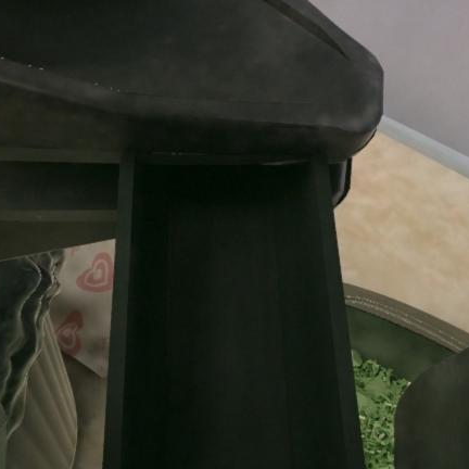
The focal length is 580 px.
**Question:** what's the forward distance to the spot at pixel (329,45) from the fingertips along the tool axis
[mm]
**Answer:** 6mm

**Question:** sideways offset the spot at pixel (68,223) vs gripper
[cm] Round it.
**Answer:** 2cm left

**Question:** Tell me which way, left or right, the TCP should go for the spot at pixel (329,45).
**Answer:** Right

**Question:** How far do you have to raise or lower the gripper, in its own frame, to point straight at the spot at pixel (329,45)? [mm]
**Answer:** 38mm up

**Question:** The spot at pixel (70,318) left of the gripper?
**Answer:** Yes

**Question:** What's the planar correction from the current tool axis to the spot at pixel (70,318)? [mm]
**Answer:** 99mm left / 157mm down

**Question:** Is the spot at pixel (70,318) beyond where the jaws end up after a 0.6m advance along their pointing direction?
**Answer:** No

